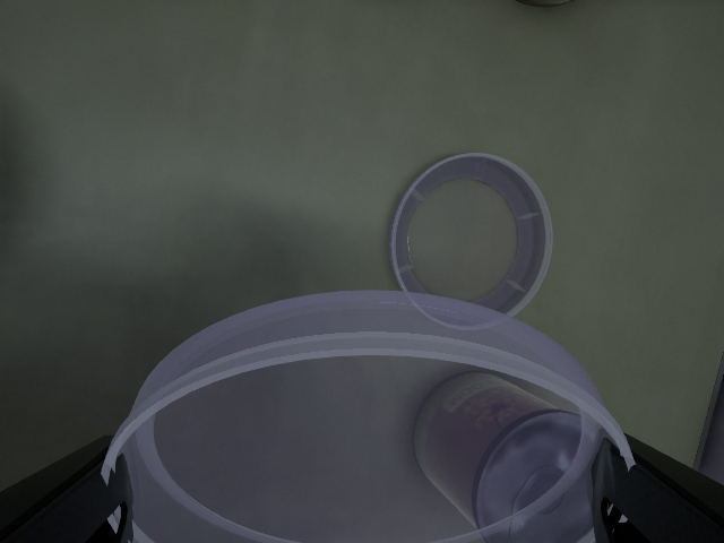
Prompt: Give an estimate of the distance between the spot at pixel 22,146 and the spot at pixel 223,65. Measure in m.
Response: 0.076 meters

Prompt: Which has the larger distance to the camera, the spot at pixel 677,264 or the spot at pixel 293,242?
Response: The spot at pixel 677,264

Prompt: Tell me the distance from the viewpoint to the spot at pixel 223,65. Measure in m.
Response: 0.238 meters

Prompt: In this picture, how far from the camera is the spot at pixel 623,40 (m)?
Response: 0.289 meters

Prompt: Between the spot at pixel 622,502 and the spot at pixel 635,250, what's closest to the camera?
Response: The spot at pixel 622,502

